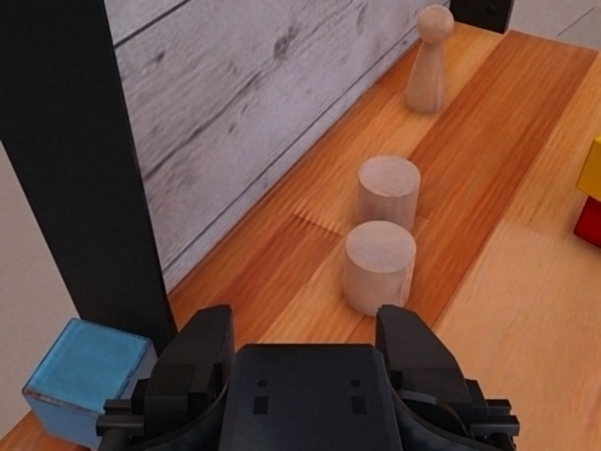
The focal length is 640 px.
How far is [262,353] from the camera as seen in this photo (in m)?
0.122

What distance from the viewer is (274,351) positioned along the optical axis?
0.123 m

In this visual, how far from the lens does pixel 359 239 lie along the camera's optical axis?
269 mm

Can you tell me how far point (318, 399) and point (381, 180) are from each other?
7.65 inches

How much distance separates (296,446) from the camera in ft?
0.324

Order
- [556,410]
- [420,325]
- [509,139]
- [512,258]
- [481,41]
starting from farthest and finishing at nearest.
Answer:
1. [481,41]
2. [509,139]
3. [512,258]
4. [556,410]
5. [420,325]

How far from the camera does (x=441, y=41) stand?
0.350m

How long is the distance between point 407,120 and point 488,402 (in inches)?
9.46

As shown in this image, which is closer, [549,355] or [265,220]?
[549,355]

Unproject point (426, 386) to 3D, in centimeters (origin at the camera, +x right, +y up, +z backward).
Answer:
(2.9, -3.8, -15.1)

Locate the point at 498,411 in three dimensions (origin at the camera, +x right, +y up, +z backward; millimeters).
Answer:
(49, -46, -158)

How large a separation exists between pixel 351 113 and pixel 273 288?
0.138m

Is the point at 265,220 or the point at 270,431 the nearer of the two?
the point at 270,431

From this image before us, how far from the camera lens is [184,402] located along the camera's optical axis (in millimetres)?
145

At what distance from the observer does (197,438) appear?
13.0 cm

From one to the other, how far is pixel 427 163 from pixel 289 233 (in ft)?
0.296

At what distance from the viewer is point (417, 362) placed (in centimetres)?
16.1
